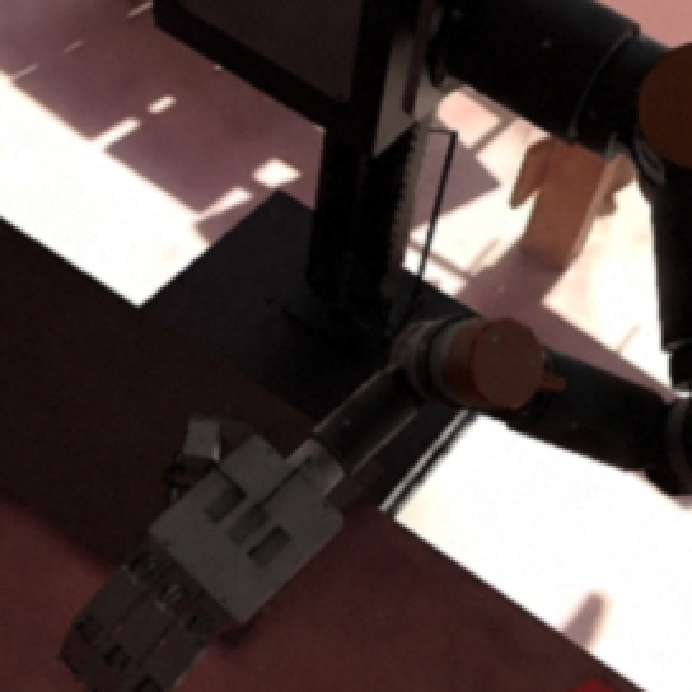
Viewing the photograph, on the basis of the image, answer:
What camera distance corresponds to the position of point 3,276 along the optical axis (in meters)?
1.439

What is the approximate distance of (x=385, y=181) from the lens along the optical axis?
70.37 inches

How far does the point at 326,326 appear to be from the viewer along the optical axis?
2001 millimetres

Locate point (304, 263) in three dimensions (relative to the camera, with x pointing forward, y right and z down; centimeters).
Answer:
(209.8, -6.8, -13.9)

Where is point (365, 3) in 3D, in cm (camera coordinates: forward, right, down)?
(119.6, 2.0, -32.9)

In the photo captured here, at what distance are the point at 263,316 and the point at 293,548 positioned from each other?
110.5cm

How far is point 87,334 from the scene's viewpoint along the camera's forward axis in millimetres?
1402

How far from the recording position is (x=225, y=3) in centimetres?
131.3

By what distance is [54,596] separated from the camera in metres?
1.227

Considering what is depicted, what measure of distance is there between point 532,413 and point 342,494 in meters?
0.374

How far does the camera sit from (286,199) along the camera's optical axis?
2.183m

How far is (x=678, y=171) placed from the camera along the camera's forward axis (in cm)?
106.6

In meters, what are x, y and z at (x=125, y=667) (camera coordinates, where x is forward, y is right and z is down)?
(0.928, -0.164, 0.242)

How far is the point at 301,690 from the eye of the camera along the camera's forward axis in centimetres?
119.2
